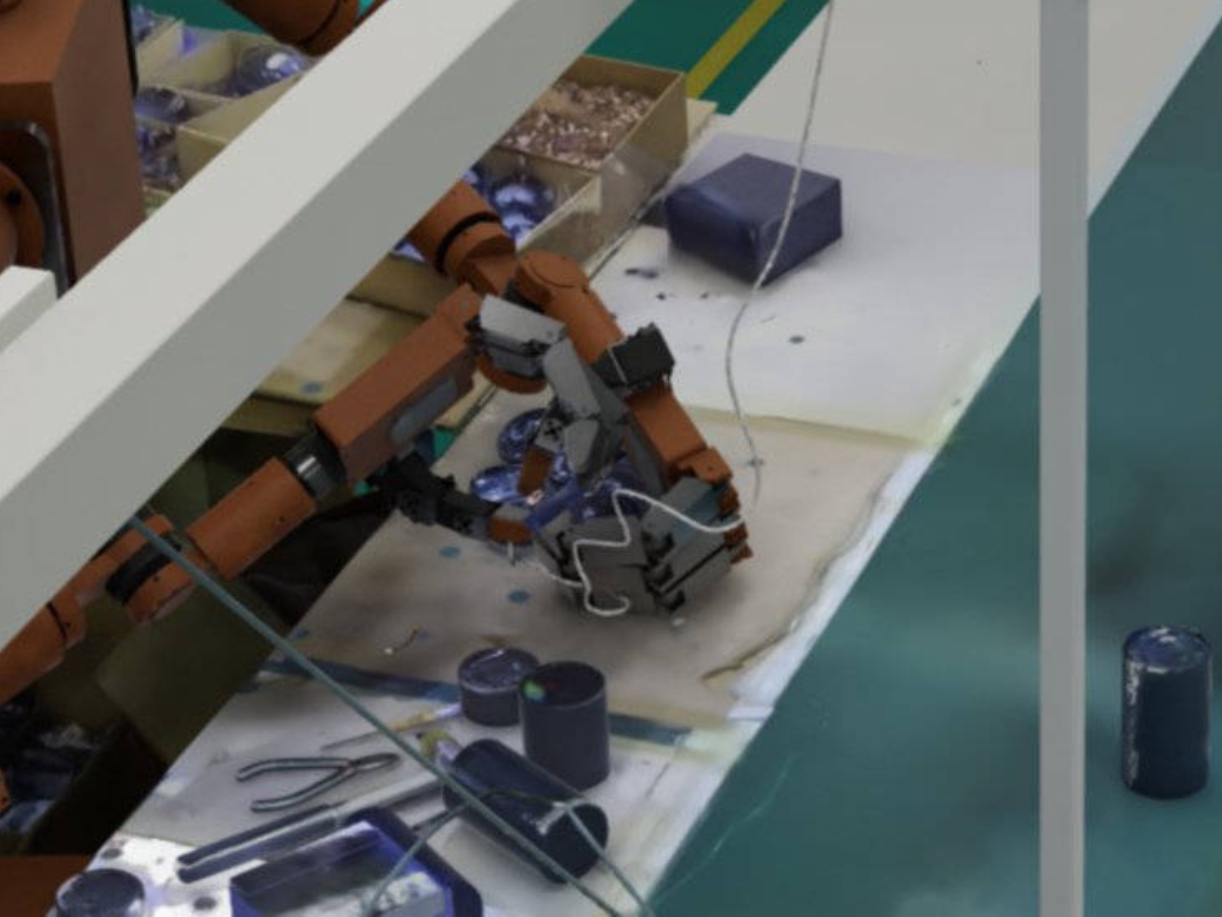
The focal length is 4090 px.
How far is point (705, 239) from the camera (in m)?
3.730
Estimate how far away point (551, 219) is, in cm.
367.2
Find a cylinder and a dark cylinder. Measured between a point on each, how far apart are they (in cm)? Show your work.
Cylinder: pixel (1167, 675), depth ~ 290.8 cm
Dark cylinder: pixel (561, 702), depth ~ 298.8 cm
Gap across the image ~ 43.0 cm
Depth gap = 298.8 - 290.8 = 8.0 cm
Total distance = sqrt(gap across the image**2 + depth gap**2) = sqrt(43.0**2 + 8.0**2) = 43.7 cm
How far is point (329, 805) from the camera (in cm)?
298.5
